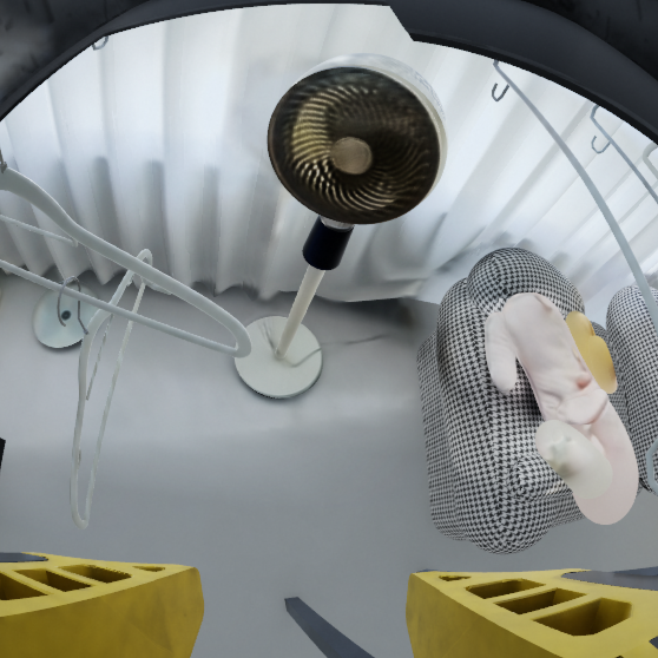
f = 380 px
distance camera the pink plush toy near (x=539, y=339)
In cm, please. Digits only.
84.5

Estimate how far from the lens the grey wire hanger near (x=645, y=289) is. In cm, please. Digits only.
13.3

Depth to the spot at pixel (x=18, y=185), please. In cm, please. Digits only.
17.4

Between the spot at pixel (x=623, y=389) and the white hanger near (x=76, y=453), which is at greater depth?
spot at pixel (x=623, y=389)

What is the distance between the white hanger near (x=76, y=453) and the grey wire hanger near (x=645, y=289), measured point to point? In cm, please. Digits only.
48.7

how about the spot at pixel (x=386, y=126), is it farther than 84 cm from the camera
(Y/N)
N.

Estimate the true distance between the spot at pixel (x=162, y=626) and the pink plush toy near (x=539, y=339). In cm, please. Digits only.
97.3

